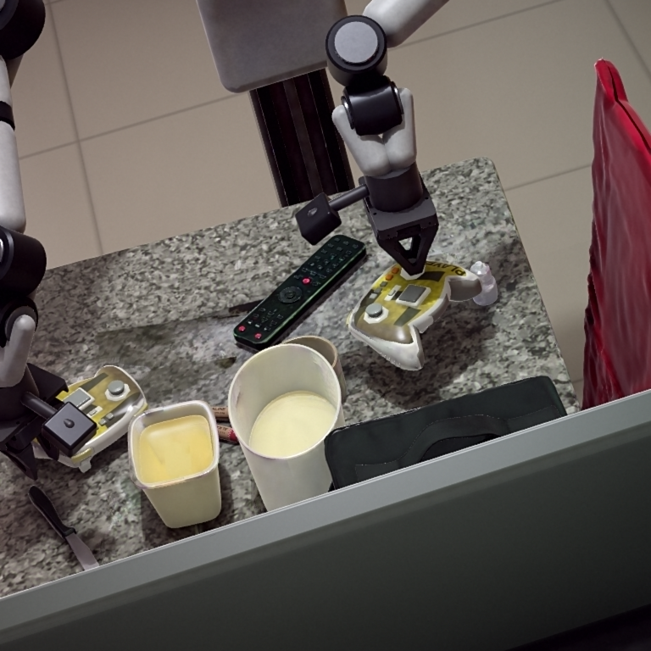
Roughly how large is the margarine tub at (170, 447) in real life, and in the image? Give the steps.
Real span ≈ 13.1 cm
Opposite edges: (168, 405), (183, 526)
Span in pixels = √((183 - 168)² + (526 - 405)²) = 122 px
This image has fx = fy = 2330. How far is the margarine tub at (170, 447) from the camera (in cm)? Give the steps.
Depth = focal length × real span / span in pixels = 2330 × 13.1 / 122 = 250.2 cm
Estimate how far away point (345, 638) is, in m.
0.920
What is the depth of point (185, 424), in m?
2.483
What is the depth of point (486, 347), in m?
2.566
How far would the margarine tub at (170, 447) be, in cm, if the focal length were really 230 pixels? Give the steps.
Depth = focal length × real span / span in pixels = 230 × 13.1 / 122 = 24.7 cm
